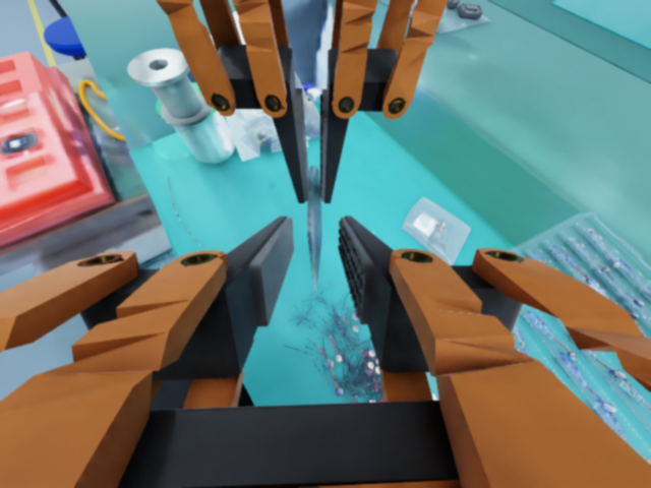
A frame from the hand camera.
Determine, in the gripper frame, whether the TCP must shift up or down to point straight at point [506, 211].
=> In the gripper frame, the vertical direction toward point [506, 211] is down.
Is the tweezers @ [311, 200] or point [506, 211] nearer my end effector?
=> That's the tweezers.
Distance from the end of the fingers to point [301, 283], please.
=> Point [301, 283] is 0.108 meters away.
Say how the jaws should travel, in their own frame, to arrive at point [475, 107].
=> 0.269 meters to the right, 0.145 meters up and 0.269 meters forward from the fingertips.
